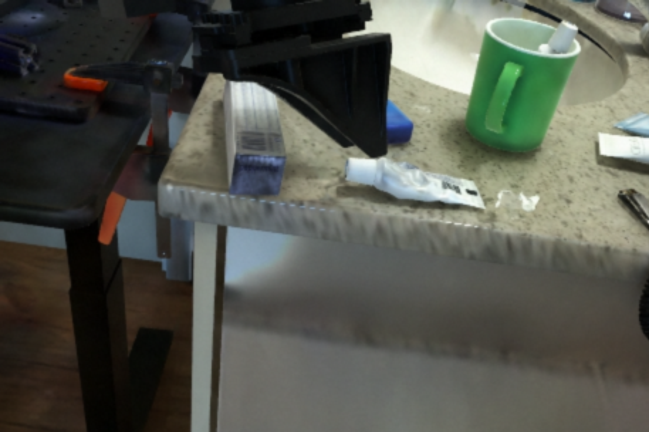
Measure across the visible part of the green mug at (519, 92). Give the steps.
True size ≈ 11.1 cm
Edge pixels: (505, 150), (536, 22)
Size in the image = sqrt((536 - 505)^2 + (150 - 22)^2) = 132 px
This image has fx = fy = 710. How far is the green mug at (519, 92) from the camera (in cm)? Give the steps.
Distance from the camera = focal length * true size / size in the image = 710 * 11.1 / 132 = 59.7 cm
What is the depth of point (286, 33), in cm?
43.2
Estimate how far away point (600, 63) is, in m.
0.929
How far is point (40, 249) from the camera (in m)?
1.691
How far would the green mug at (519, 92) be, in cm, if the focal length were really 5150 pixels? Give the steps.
Distance from the camera = focal length * true size / size in the image = 5150 * 11.1 / 132 = 433.1 cm
